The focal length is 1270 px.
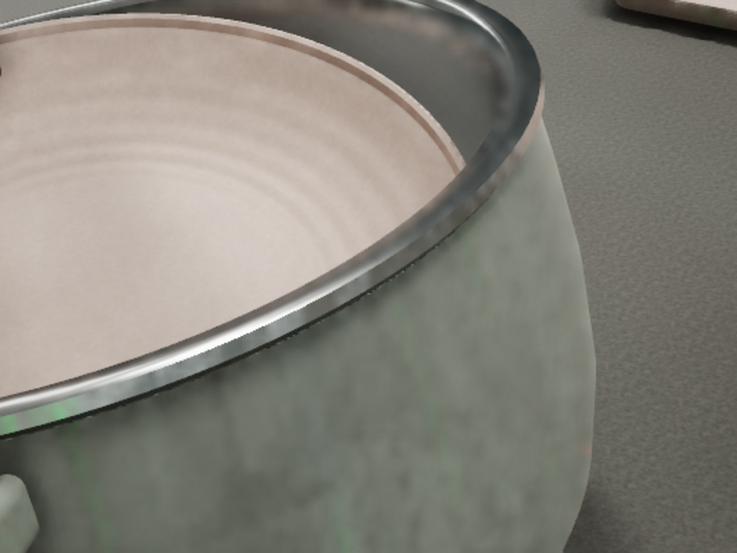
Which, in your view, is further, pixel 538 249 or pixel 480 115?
pixel 480 115

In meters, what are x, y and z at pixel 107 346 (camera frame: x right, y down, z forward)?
(-0.066, 0.018, 0.322)

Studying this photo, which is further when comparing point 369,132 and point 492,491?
point 369,132

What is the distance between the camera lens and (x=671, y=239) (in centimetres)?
49.0

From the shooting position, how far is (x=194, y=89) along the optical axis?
0.384 meters

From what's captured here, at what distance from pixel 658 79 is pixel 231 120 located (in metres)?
0.311

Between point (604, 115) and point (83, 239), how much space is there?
32.0 cm

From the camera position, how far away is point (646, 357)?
1.396 feet

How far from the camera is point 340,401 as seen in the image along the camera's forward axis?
0.756 ft

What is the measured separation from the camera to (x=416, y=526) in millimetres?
247

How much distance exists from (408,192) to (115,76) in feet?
0.343

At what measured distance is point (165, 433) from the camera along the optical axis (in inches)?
8.53

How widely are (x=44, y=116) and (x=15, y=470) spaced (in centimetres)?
19.1

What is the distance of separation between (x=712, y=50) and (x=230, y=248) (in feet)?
1.249

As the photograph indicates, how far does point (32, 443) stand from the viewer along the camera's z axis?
0.211 meters

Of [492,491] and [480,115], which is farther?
[480,115]

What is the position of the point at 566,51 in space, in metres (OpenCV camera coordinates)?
(0.105, -0.120, 0.681)

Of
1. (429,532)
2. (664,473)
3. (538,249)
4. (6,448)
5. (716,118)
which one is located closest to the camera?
(6,448)

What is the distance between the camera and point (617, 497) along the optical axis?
0.368 m

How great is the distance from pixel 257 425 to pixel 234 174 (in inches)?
6.23

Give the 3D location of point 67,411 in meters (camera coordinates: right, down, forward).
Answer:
(-0.049, 0.022, 0.207)

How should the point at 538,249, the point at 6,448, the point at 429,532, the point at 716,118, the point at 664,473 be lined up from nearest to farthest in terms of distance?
the point at 6,448, the point at 429,532, the point at 538,249, the point at 664,473, the point at 716,118

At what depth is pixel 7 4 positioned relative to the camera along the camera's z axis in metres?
0.985
